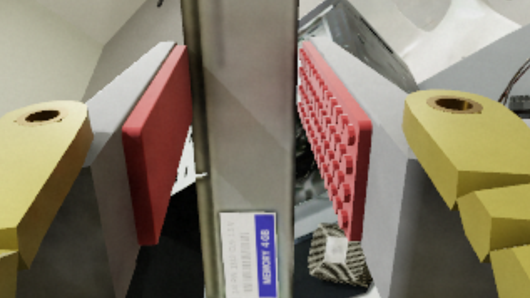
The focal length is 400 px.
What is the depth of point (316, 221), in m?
0.525
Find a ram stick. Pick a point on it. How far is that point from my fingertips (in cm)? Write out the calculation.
Where the fingertips would meet: pixel (243, 82), depth ≈ 11.2 cm
Ram stick: pixel (246, 56), depth ≈ 10.9 cm
Forward = object depth - fingertip depth = 10.9 - 11.2 = -0.3 cm
Right of the fingertips ≈ 0.1 cm
Down from the fingertips ≈ -0.7 cm
Straight-line distance = sqrt(forward^2 + right^2 + down^2) = sqrt((-0.3)^2 + 0.1^2 + (-0.7)^2) = 0.8 cm
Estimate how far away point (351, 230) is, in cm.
6.4
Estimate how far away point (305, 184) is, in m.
0.589
